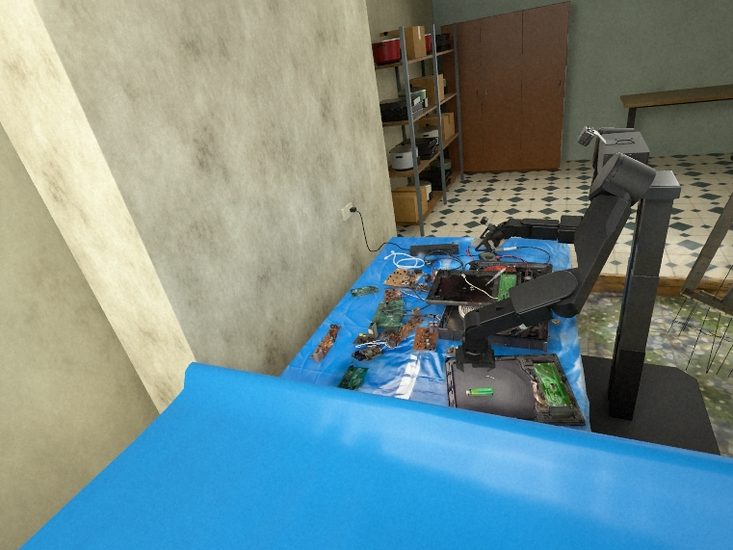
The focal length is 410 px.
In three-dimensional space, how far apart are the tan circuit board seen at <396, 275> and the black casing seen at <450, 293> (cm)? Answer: 43 cm.
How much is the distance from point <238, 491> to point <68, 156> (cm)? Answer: 107 cm.
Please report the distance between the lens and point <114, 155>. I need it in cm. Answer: 118 cm.
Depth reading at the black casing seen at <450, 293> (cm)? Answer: 179 cm.
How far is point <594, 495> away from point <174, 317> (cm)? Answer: 130 cm.
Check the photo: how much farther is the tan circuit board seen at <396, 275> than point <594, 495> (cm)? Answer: 129 cm.
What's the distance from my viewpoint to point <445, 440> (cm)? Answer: 102 cm.
